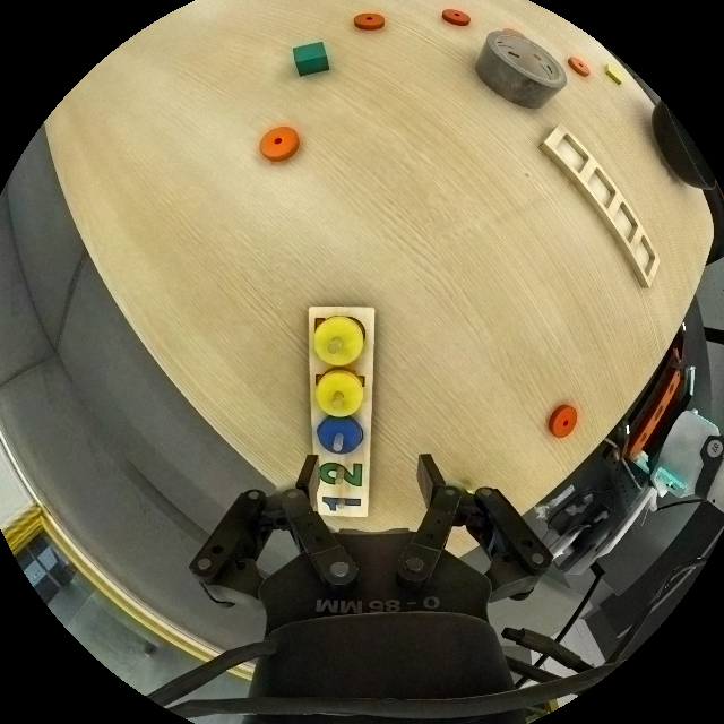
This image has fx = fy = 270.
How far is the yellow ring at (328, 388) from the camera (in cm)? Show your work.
Physical size ≈ 3.7 cm
Edge pixels: (315, 393), (363, 393)
Apparent size = 363 − 315 = 48 px
Distance from the camera = focal length × physical size / apparent size = 270 × 3.7 / 48 = 20.8 cm
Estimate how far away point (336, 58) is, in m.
0.165
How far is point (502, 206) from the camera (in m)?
0.202
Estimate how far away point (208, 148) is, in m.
0.193
